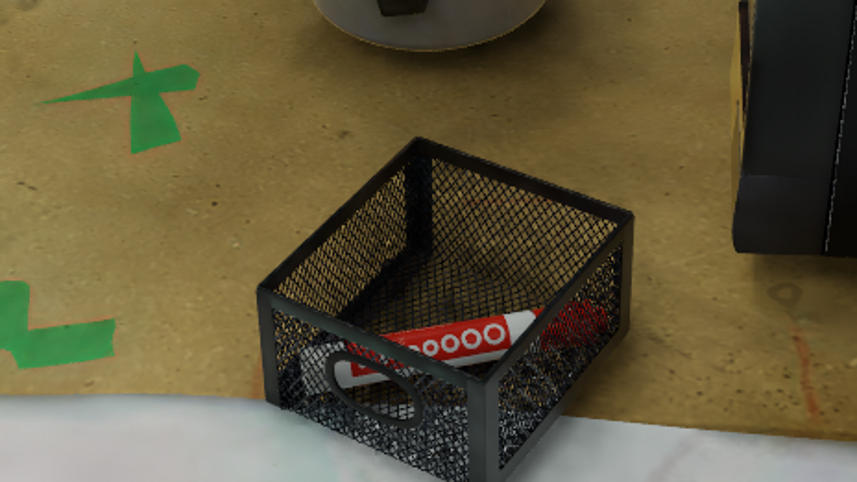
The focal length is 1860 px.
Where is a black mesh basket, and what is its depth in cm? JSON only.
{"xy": [285, 390], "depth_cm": 72.5}
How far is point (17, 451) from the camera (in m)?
0.717
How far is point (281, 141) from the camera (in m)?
0.846
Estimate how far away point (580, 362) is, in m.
0.727
